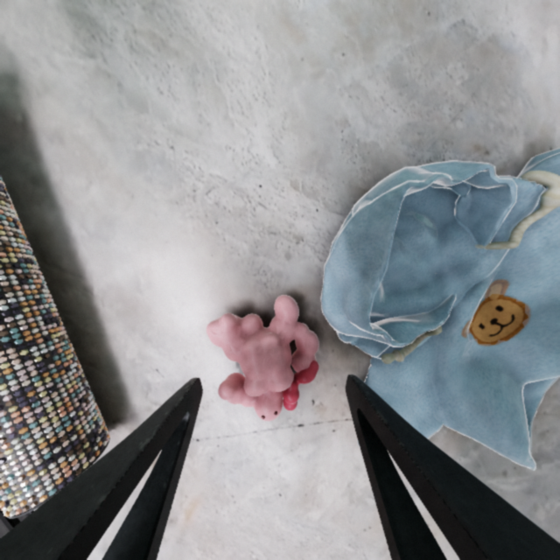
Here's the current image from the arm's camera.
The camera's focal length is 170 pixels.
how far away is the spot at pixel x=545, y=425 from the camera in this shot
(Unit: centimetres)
13.1 centimetres
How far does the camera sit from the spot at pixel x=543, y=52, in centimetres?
11.2 centimetres
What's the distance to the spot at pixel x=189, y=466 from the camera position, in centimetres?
12.6 centimetres
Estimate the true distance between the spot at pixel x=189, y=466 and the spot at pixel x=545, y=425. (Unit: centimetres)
26.6 centimetres
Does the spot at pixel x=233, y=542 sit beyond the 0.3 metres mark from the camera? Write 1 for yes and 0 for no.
0
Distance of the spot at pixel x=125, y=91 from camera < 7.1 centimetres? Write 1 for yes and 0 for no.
0
